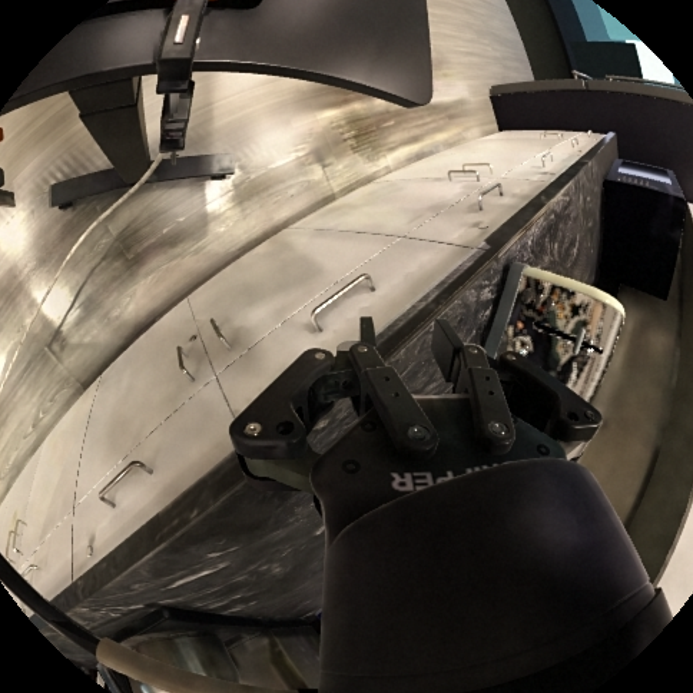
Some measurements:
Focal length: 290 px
From the viewpoint, the cabinet door near (x=318, y=264) is farther than pixel (x=387, y=55) by approximately sixteen inches.
The distance from the camera to pixel (x=194, y=418) is fourteen inches.
distance from pixel (x=194, y=418) to the cabinet door near (x=318, y=264) is roughly fourteen inches
The actual distance between pixel (x=549, y=291) and pixel (x=257, y=151) is close to thirty-eight inches.
A straight line from pixel (x=627, y=484) to pixel (x=451, y=430) would be thirty-four inches long.
The distance from pixel (x=387, y=55) to pixel (x=430, y=380) is thirteen inches.
Along the camera's viewing axis, pixel (x=257, y=151) is thirty-two inches out.
